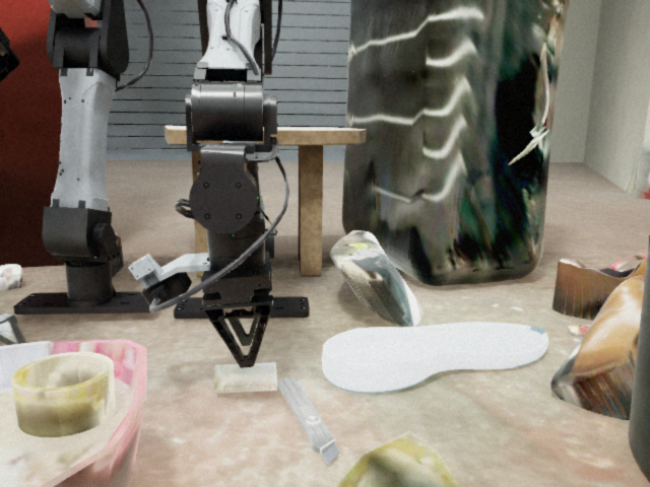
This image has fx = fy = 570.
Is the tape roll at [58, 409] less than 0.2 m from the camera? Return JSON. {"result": false}
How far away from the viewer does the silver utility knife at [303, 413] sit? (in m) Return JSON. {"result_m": 0.555}
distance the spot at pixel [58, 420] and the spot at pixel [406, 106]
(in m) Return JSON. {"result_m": 0.759}
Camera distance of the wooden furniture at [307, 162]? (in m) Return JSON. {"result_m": 1.004}
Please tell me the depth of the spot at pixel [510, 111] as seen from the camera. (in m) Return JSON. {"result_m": 0.921}
